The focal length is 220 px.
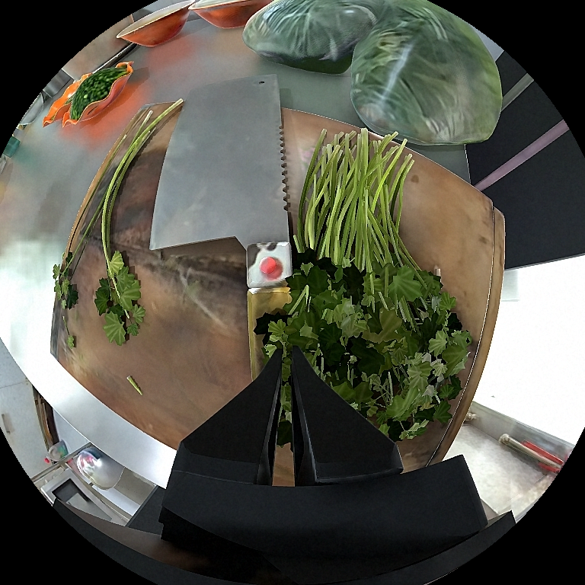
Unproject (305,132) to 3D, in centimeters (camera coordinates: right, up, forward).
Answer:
(1.0, 12.8, 14.6)

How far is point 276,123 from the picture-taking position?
143mm

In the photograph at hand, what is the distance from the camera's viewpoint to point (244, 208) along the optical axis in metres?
0.14

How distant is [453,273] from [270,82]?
0.24 m

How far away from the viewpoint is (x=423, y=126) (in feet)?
0.45

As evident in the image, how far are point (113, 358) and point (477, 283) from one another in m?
0.31

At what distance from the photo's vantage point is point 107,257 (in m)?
0.13

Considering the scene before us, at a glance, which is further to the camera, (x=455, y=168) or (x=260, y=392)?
(x=455, y=168)

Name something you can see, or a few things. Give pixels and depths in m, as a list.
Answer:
- loose herb sprig [57, 286]: 0.131 m
- cleaver knife [193, 200]: 0.136 m

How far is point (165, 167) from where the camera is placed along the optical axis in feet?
0.46

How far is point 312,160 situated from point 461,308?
0.526 feet

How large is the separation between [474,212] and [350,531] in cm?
22.9

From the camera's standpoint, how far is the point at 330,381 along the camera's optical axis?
0.11 metres

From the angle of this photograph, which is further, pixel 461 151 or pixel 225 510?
pixel 461 151

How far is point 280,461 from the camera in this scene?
0.428ft

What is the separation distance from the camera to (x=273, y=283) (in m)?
0.12

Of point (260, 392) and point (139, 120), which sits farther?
point (139, 120)

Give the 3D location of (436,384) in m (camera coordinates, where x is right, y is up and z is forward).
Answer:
(0.094, -0.060, 0.115)
